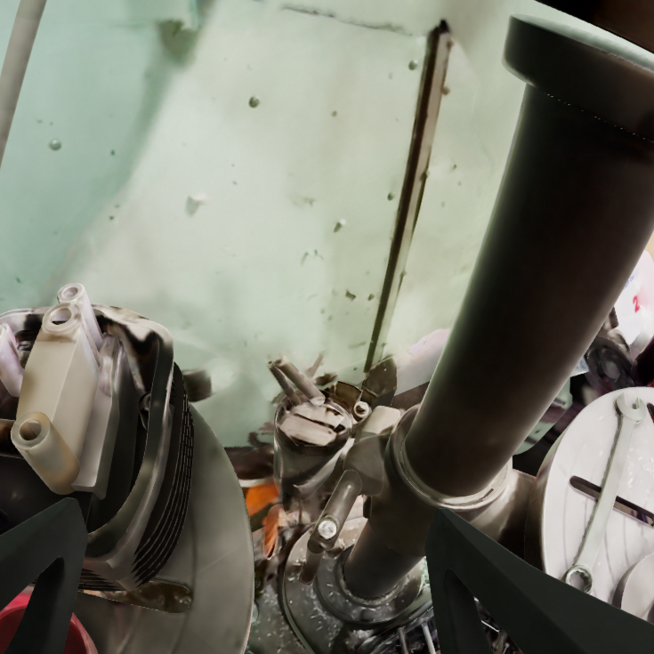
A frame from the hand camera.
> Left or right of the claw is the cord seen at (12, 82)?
Easy: left.
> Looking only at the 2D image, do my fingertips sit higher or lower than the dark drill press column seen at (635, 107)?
In the 2D image, the fingertips appear lower than the dark drill press column seen at (635, 107).
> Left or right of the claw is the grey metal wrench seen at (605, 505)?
Easy: right.
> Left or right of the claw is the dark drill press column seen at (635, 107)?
Easy: right.
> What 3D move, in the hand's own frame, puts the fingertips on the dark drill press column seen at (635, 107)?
Go 120 mm right, 108 mm up and 49 mm forward.
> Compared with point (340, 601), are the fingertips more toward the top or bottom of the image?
The fingertips are closer to the top edge than point (340, 601).
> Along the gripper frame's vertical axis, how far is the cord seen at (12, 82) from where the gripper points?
Shift 113 mm up.
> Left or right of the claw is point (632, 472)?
Easy: right.
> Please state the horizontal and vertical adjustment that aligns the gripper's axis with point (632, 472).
To line the gripper up with point (632, 472) in its own frame, it should move 299 mm right and 137 mm down.
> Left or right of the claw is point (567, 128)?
Easy: right.
